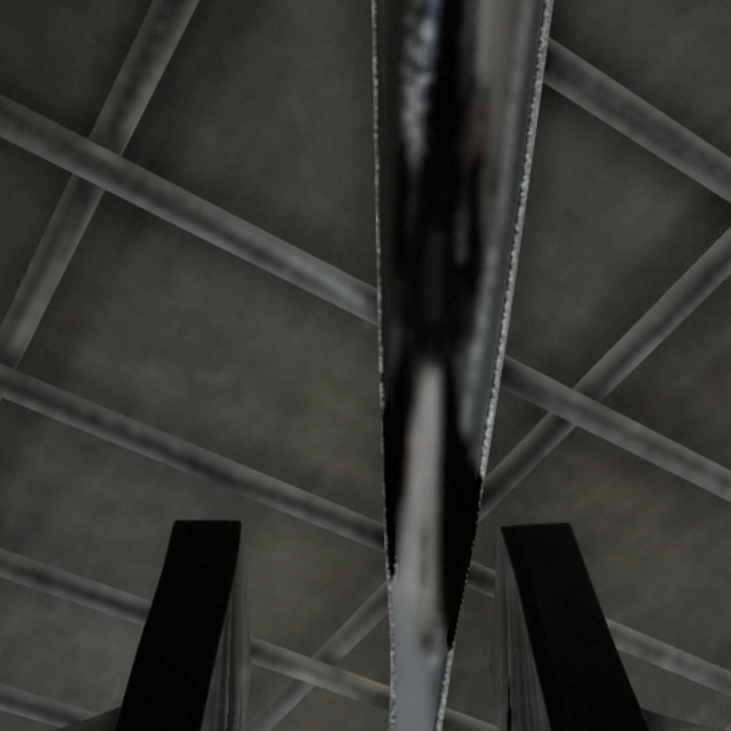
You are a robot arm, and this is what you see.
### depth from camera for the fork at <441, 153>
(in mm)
The depth is 69 mm.

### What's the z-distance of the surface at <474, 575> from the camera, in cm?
It's roughly 11.3 cm from the lens.

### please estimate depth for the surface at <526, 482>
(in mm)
That's 138 mm.

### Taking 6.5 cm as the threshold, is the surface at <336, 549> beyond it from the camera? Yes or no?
Yes

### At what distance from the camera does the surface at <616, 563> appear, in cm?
14.9 cm.

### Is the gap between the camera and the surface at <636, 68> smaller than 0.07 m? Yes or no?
No

